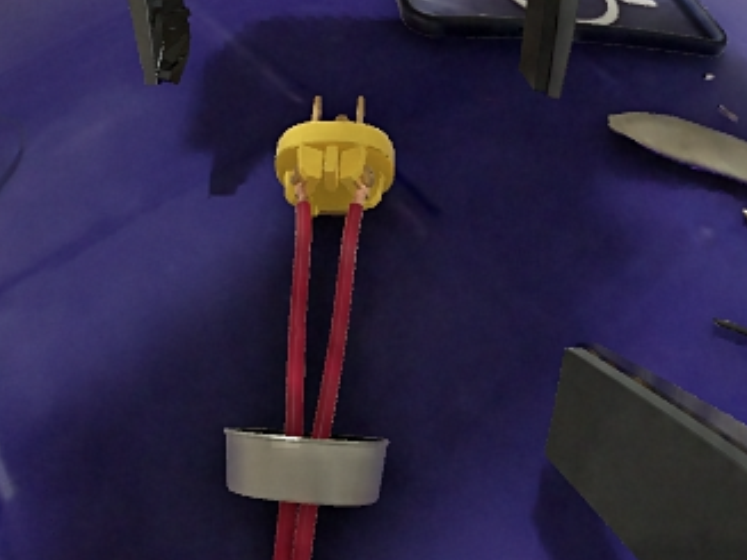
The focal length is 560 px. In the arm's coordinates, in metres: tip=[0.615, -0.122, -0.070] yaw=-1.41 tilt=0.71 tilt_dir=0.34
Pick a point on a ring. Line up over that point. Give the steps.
Ring: pixel (325, 460)
Spot straight below the gripper: (293, 444)
Error right in the picture ≈ 0.006 m
Error up in the picture ≈ -0.003 m
Picture right, in the arm's axes = (cos(yaw), sin(yaw)) = (cos(-1.41), sin(-1.41)) = (0.160, -0.987)
Picture up, in the arm's axes = (-sin(yaw), cos(yaw)) = (0.987, 0.160)
Move = error right · picture right + error up · picture up = 0.006 · (0.160, -0.987) + (-0.003) · (0.987, 0.160) = (-0.002, -0.006) m
New position = tip + move = (0.615, -0.122) + (-0.002, -0.006) = (0.613, -0.128) m
Distance to move = √((-0.002)² + (-0.006)²) = 0.006 m
Lined up to begin with (within 0.02 m)? 0.006 < 0.02, so yes
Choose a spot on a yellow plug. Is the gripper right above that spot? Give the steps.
Yellow plug: pixel (327, 156)
Spot straight below the gripper: (293, 444)
Error right in the picture ≈ 0.008 m
Error up in the picture ≈ 0.074 m
Picture right, in the arm's axes = (cos(yaw), sin(yaw)) = (cos(-1.41), sin(-1.41)) = (0.160, -0.987)
Picture up, in the arm's axes = (-sin(yaw), cos(yaw)) = (0.987, 0.160)
Move = error right · picture right + error up · picture up = 0.008 · (0.160, -0.987) + 0.074 · (0.987, 0.160) = (0.074, 0.004) m
New position = tip + move = (0.615, -0.122) + (0.074, 0.004) = (0.689, -0.118) m
Distance to move = √(0.074² + 0.004²) = 0.074 m
Lined up (within 0.02 m)? 0.074 ≥ 0.02, so no
